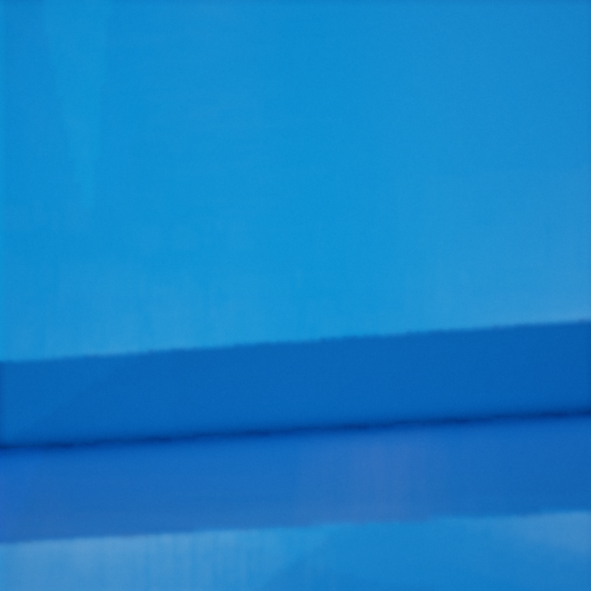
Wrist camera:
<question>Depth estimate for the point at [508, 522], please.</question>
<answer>2.1 centimeters</answer>
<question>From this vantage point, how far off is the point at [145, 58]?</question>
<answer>2.5 centimeters</answer>
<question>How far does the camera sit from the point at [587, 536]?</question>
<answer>2.1 centimeters</answer>
